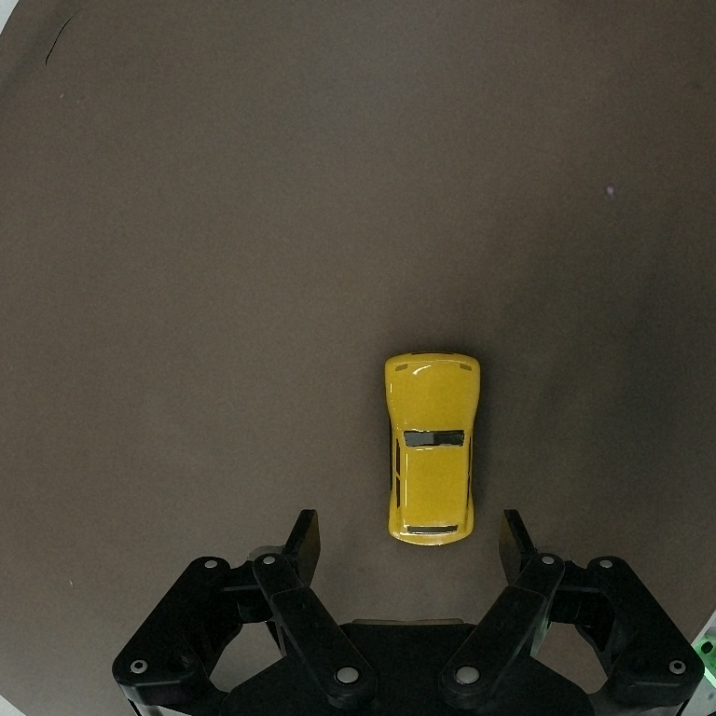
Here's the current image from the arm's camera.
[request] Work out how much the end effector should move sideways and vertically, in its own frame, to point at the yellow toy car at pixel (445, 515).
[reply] Right 1.8 centimetres / down 1.0 centimetres.
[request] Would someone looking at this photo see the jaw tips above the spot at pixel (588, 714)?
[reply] Yes.
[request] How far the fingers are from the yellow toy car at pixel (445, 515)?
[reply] 3.1 centimetres.
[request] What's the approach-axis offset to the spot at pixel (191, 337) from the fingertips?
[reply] 5.8 centimetres.
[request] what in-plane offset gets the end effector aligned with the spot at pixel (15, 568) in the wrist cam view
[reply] Left 37.0 centimetres / down 13.6 centimetres.
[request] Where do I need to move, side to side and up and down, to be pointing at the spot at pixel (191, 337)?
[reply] Left 12.4 centimetres / up 7.4 centimetres.
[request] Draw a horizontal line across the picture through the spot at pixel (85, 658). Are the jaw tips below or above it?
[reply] Above.
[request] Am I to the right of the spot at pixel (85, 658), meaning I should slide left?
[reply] Yes.
